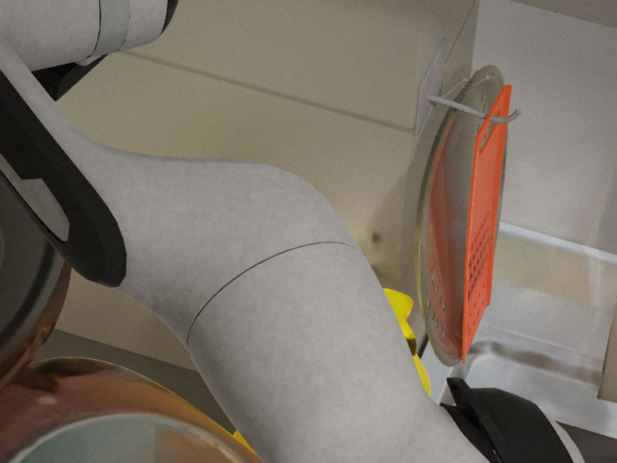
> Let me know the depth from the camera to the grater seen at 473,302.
About 2.01 m.
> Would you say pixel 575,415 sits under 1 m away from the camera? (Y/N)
N.
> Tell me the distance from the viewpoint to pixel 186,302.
About 1.24 m.
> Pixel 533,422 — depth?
About 1.25 m.
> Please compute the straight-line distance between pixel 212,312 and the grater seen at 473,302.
About 0.81 m.
